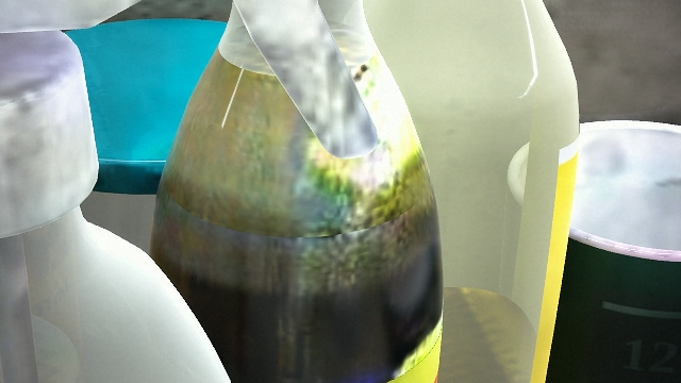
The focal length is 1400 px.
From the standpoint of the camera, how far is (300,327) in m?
0.293

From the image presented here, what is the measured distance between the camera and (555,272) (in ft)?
1.194

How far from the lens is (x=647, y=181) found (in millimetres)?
477

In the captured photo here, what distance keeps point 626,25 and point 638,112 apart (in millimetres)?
33

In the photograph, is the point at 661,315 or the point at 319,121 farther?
the point at 661,315

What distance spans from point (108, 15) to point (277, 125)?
0.129 metres

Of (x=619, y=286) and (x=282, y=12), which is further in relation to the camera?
(x=619, y=286)

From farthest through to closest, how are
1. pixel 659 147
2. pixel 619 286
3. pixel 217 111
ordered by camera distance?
pixel 659 147 → pixel 619 286 → pixel 217 111

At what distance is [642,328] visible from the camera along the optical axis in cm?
40.4

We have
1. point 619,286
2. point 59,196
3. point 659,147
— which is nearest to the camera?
point 59,196

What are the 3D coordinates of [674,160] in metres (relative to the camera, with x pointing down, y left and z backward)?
(-0.011, -0.113, -0.471)

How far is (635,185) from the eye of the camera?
479 millimetres

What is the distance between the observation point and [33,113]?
0.158 meters

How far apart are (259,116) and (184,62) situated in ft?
0.411

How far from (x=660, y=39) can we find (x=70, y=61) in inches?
12.86

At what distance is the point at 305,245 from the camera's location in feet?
0.944

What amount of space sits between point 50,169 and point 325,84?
0.112ft

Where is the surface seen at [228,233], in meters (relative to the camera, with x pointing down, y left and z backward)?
(0.009, 0.023, -0.290)

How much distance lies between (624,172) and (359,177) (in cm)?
20.9

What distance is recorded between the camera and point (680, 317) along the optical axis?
401mm

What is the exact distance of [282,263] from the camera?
28.8 cm

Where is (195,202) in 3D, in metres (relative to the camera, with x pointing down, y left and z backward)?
(0.002, 0.031, -0.294)

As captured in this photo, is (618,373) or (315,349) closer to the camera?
(315,349)
